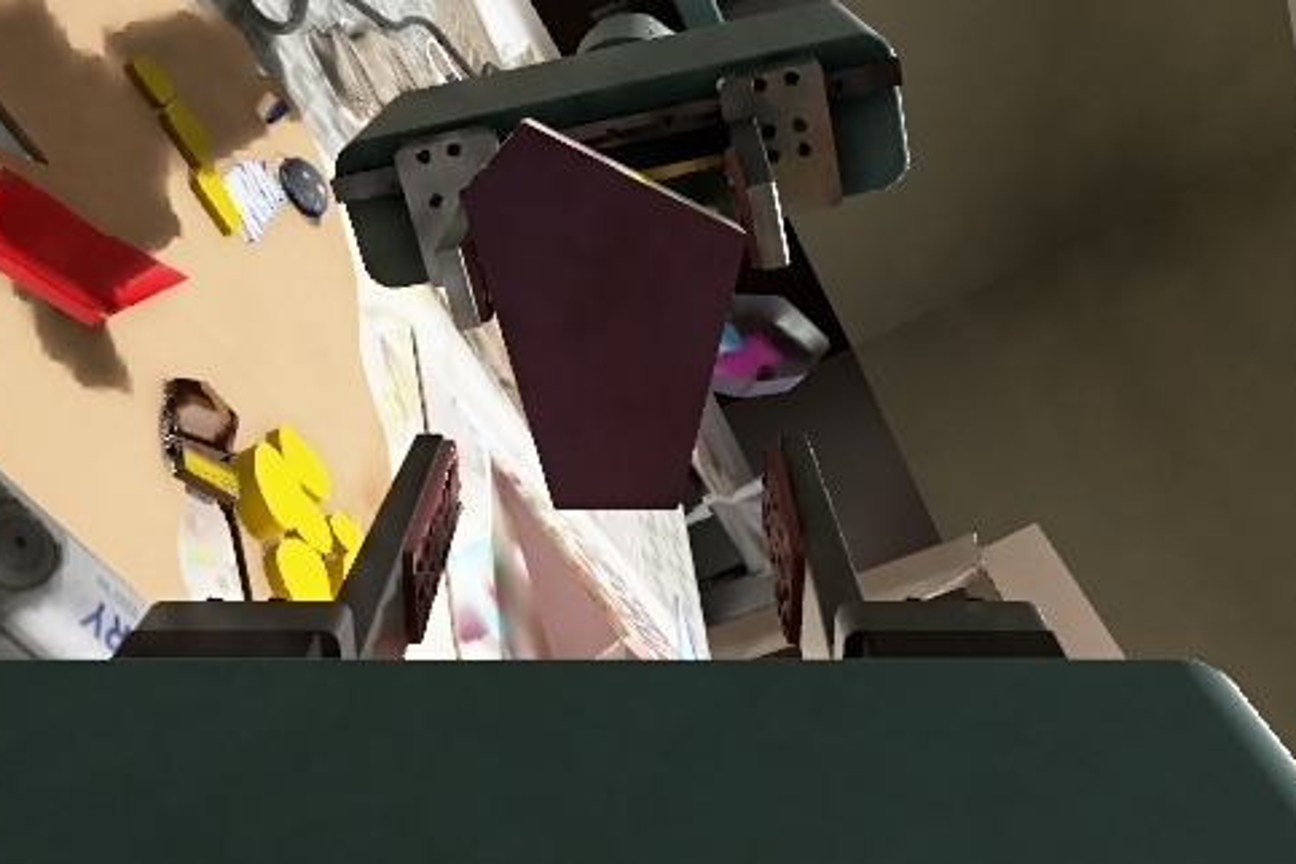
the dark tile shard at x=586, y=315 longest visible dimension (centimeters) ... 6.7
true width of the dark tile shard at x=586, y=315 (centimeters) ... 4.7
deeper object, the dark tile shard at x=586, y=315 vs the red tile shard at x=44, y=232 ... red tile shard
